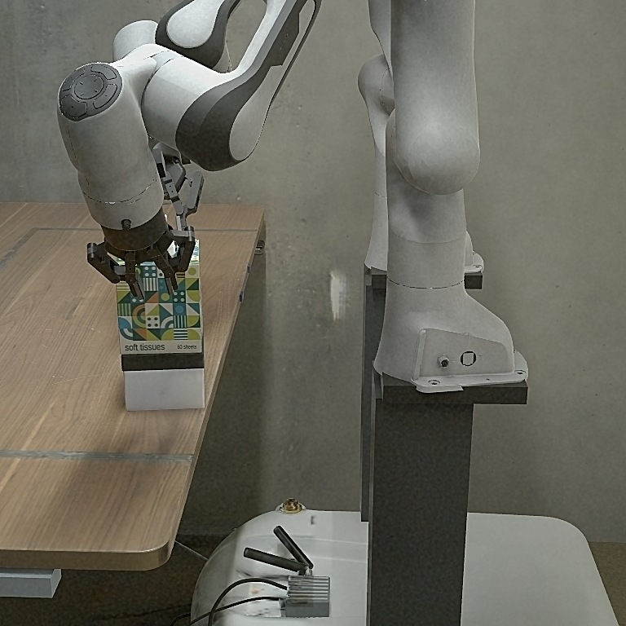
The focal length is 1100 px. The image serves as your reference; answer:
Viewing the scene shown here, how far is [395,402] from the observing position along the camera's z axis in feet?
5.083

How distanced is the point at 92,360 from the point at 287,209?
0.989 m

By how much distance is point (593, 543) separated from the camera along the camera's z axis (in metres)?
2.832

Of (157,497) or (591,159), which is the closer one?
(157,497)

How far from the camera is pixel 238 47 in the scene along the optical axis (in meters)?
2.461

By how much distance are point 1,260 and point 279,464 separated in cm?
96.6

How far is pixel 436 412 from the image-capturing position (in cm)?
157.0

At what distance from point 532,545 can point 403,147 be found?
1.022 meters

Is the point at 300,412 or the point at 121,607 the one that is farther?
the point at 300,412

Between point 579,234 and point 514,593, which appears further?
point 579,234

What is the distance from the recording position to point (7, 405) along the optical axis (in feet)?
5.030

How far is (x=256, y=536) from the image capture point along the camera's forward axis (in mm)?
2152

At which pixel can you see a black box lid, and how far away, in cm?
(182, 359), 149.6 cm

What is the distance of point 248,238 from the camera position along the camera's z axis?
2314 mm

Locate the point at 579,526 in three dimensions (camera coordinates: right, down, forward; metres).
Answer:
(0.689, 0.552, 2.826)

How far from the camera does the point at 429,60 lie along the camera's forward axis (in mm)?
1411

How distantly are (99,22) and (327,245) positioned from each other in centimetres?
72.5

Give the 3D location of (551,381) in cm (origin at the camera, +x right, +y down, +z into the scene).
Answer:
(58.7, 17.0, 269.6)
